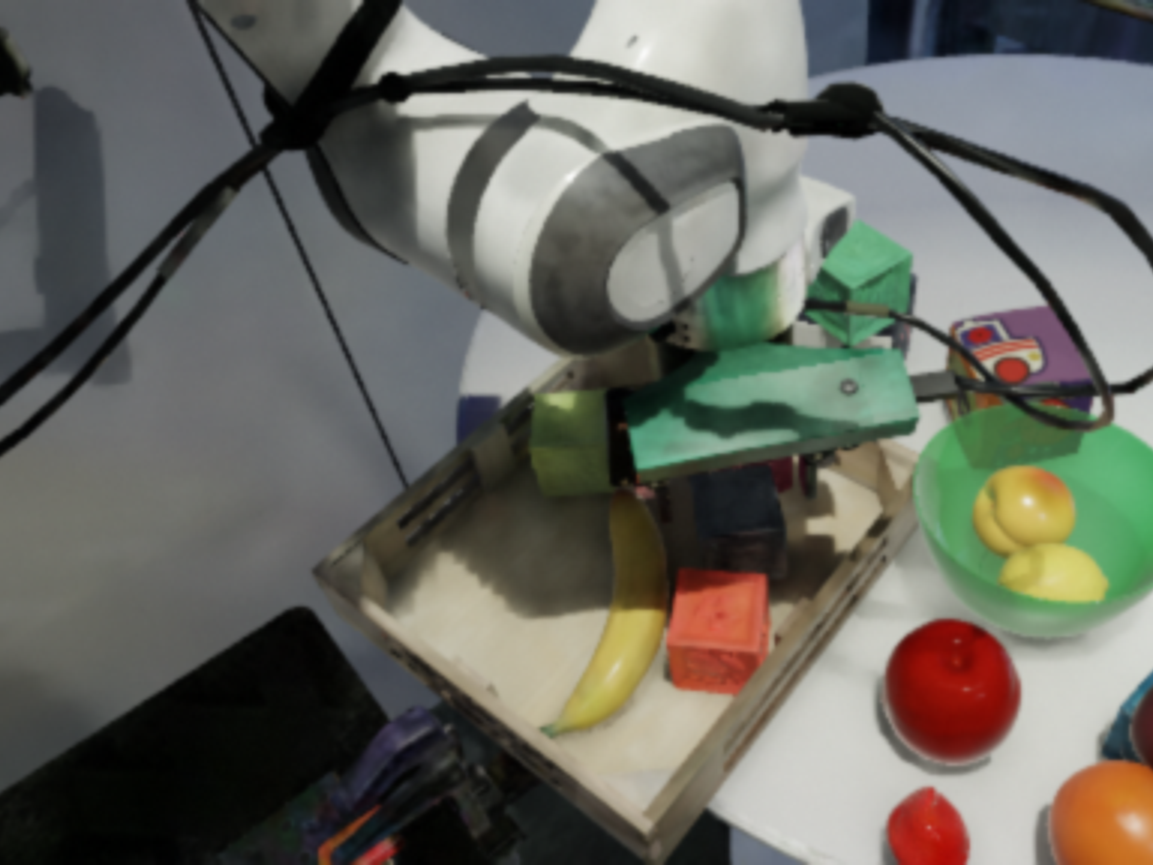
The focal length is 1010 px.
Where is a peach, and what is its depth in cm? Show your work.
Location: (1025, 506)
Opposite edges: (972, 512), (1074, 512)
Size in the image = 1074 - 972 = 102 px
True size ≈ 6.1 cm
Depth = focal length · true size / size in the image = 1010 · 6.1 / 102 = 60.4 cm
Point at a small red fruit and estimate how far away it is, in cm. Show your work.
Location: (941, 839)
Opposite edges: (886, 825), (966, 825)
Size in the image = 966 - 886 = 80 px
True size ≈ 3.9 cm
Depth = focal length · true size / size in the image = 1010 · 3.9 / 80 = 49.2 cm
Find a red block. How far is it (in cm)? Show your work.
Location: (731, 647)
Opposite edges: (714, 693), (723, 570)
Size in the image = √((723 - 714)² + (693 - 570)²) = 123 px
True size ≈ 7.4 cm
Depth = focal length · true size / size in the image = 1010 · 7.4 / 123 = 60.8 cm
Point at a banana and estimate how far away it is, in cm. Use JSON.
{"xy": [608, 671], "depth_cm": 58.8}
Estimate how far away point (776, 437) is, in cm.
45.8
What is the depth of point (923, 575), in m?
0.656
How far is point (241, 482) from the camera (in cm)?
130.1
